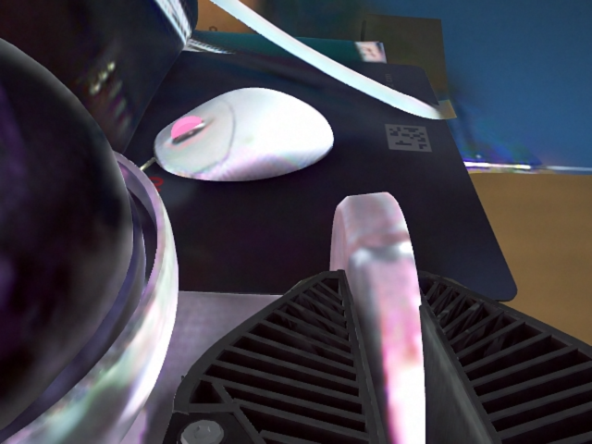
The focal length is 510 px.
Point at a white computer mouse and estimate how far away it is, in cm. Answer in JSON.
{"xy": [197, 149], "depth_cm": 28.4}
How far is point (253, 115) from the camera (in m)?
0.284
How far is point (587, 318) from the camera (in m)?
1.154
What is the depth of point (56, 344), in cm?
7.5
